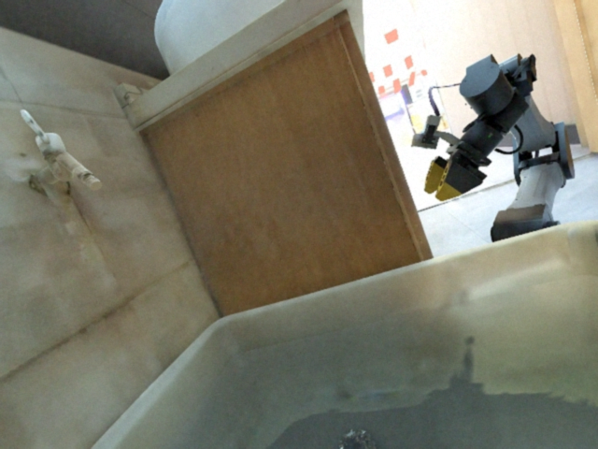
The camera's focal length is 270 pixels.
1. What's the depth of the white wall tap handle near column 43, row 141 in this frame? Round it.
34 cm.
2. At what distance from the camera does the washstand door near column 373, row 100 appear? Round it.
42 cm.
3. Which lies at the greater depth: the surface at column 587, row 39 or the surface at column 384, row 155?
The surface at column 587, row 39.
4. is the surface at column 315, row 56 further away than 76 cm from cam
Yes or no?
No.
